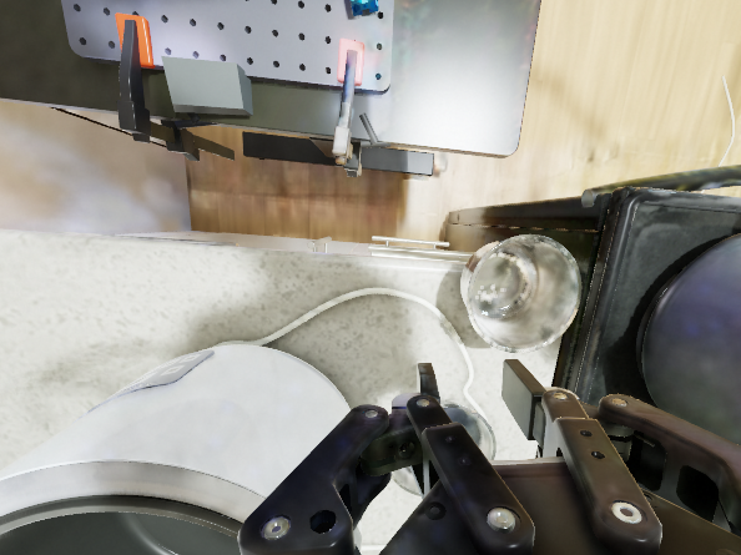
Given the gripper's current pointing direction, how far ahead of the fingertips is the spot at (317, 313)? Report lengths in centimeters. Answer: 20.5
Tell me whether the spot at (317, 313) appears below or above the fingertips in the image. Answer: above
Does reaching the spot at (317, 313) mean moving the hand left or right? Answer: left
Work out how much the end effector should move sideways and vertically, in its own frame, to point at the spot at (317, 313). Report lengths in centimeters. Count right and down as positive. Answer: [-12.2, 1.9]
